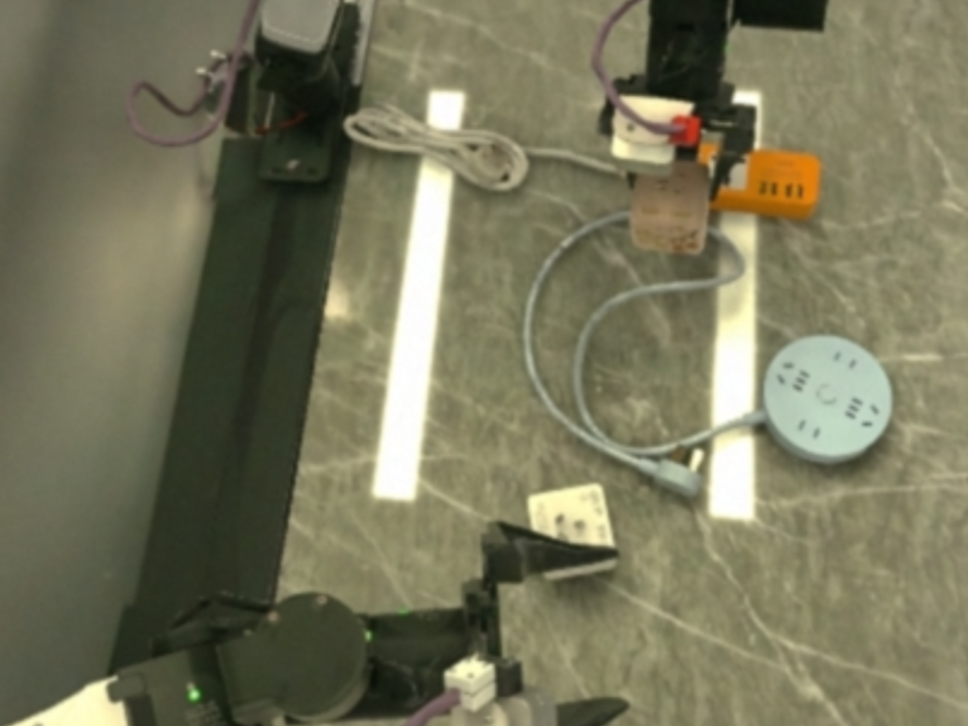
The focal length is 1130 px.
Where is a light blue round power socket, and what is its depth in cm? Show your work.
Location: (813, 390)
Edges: (796, 453), (855, 344)
Apparent size = √((855 − 796)² + (453 − 344)²) = 124 px
Real size ≈ 10.3 cm
Distance from the camera = focal length × real size / apparent size = 1130 × 10.3 / 124 = 93.9 cm
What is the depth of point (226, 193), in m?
1.09
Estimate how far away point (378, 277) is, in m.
1.04
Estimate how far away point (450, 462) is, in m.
0.97
